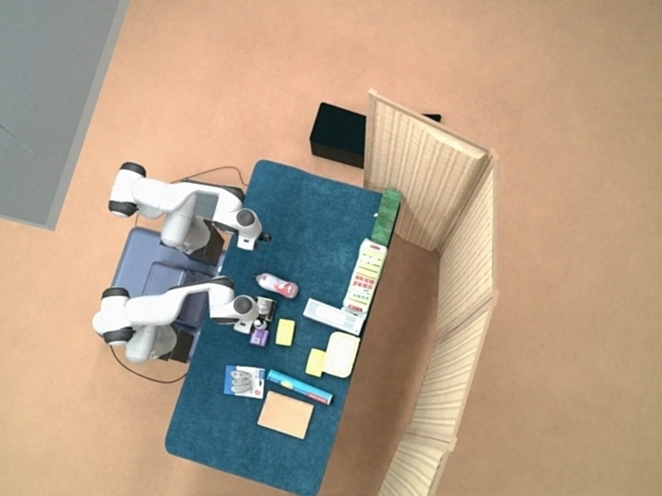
the folding screen seen at x=443, y=177 distance to camera (meters):
3.1
estimated depth of the yellow sponge seen at x=286, y=325 (meters):
3.5
the brown spiral notebook seen at x=290, y=413 camera distance (meters):
3.5
distance camera to the spot at pixel x=400, y=183 (meters):
3.5
the spot at pixel x=195, y=387 depth (from camera) (meters):
3.5
the spot at pixel x=169, y=237 depth estimate (meters):
3.3
camera range to the spot at pixel x=323, y=234 (meters):
3.7
deeper object, the spot at pixel x=171, y=257 vs the spot at pixel x=418, y=194:
spot at pixel x=171, y=257
